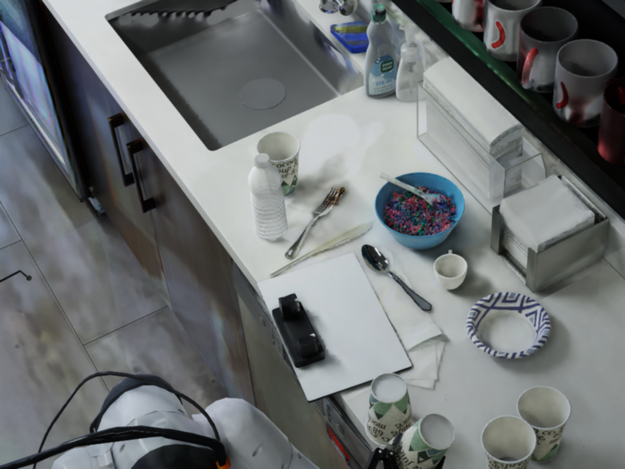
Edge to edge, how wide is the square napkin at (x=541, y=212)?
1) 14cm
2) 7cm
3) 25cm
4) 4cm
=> 1) 14cm
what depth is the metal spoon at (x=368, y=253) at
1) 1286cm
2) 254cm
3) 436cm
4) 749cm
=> 2) 254cm
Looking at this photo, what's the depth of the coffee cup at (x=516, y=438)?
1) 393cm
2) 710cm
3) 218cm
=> 3) 218cm
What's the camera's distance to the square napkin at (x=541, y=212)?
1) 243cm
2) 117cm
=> 1) 243cm
